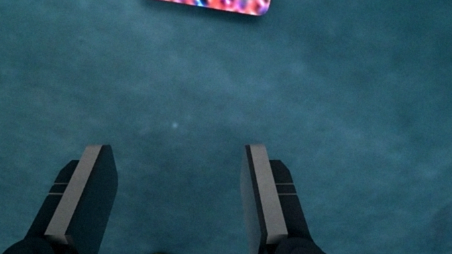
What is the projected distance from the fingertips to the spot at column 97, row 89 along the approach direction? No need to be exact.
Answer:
Estimated 7 cm.
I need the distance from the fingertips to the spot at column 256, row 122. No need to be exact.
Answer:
Something like 9 cm.
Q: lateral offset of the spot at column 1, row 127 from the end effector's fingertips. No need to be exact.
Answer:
Approximately 11 cm left.
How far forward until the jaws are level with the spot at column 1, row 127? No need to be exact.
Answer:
Close to 7 cm.
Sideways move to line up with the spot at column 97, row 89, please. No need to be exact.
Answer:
5 cm left, more or less.
